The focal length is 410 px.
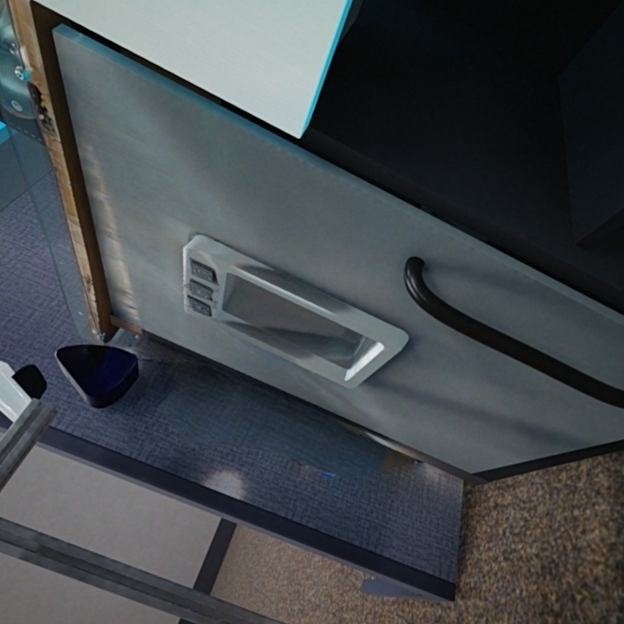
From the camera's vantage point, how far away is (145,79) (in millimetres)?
216

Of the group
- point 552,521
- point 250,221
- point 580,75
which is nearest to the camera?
point 250,221

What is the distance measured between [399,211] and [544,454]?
1.058 ft

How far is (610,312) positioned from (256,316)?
0.899 feet

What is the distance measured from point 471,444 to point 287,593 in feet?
2.843

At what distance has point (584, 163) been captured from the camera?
27.4 cm

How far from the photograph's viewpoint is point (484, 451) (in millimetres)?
444

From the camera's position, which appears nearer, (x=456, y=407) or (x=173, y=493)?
(x=456, y=407)

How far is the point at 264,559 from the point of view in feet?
4.649

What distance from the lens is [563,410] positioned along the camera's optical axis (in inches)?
13.11

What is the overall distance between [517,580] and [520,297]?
0.335m

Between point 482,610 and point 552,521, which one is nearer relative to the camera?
point 552,521

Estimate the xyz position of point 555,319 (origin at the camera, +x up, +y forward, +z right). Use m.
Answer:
(-0.005, 0.255, 0.153)

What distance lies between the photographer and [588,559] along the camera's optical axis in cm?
35.2

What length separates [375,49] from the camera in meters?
0.289

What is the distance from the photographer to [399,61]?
0.954ft

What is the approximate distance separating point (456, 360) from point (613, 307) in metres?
0.215

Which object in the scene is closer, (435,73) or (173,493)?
(435,73)

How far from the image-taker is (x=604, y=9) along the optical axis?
336 millimetres

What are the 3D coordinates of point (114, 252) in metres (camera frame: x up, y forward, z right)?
(0.051, 0.361, -0.171)

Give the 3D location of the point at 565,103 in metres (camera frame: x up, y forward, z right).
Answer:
(0.174, 0.341, 0.212)

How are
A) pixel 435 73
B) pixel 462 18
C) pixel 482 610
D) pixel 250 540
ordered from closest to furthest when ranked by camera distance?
pixel 435 73 → pixel 462 18 → pixel 482 610 → pixel 250 540

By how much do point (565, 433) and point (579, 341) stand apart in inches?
5.59
